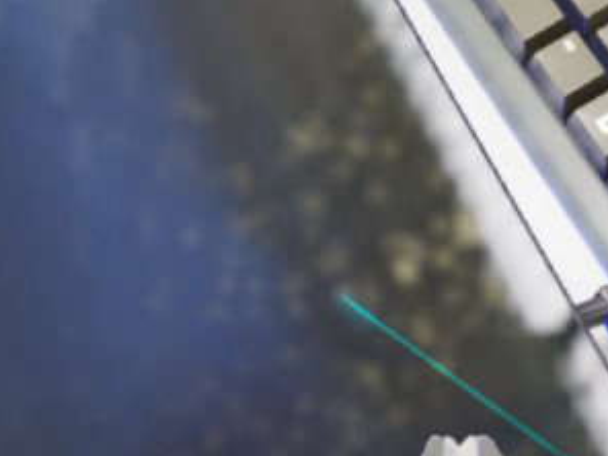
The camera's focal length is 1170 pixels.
Prompt: What is the depth separation between point (x=224, y=120) and point (x=438, y=21), the farther of the two, in inches? Just the number.
Response: 8.3

Prompt: What's the distance to point (x=296, y=226) from the camera position, in inches? Just the number.
Response: 6.6

Prompt: What's nearer the camera in this picture, point (x=239, y=280) or point (x=362, y=165)?
Response: point (x=239, y=280)

Prompt: I'd like the distance from the camera to point (x=278, y=344). (Unit: inches) Just the number.
Response: 5.5

Prompt: Based on this photo, what's the distance between point (x=239, y=280) and point (x=296, y=226), in inches? Just the number.
Response: 1.1

Prompt: Where along the depth axis is point (x=364, y=327), counting from the camera, in inches? Just the number.
Response: 6.5

